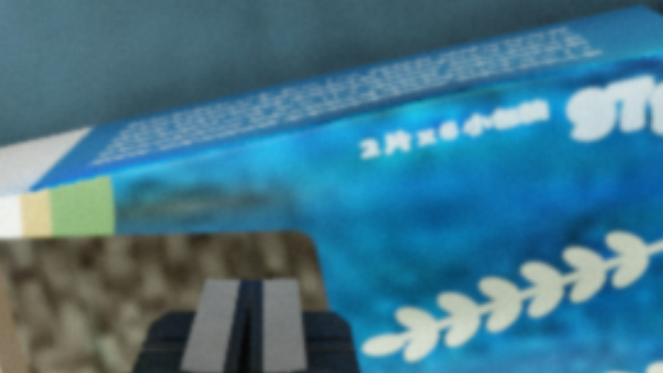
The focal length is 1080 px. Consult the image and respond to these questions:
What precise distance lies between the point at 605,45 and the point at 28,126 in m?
0.121

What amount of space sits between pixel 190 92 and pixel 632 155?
9.4 centimetres

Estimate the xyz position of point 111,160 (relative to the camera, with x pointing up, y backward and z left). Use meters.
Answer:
(0.005, -0.190, 0.039)

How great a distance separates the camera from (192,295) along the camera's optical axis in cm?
18.9

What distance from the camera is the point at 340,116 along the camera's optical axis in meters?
0.183

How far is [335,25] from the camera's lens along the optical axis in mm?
228

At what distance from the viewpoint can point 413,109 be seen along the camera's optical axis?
18.2 centimetres

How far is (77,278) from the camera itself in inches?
7.37

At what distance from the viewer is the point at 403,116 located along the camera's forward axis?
18.2 centimetres

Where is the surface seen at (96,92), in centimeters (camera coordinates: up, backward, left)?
(2.0, -22.9, 5.1)

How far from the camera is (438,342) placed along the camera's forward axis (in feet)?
0.633

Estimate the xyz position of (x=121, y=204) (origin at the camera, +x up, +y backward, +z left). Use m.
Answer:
(-0.003, -0.184, 0.036)

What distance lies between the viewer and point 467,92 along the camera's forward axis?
181mm

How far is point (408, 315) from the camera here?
19.1 cm
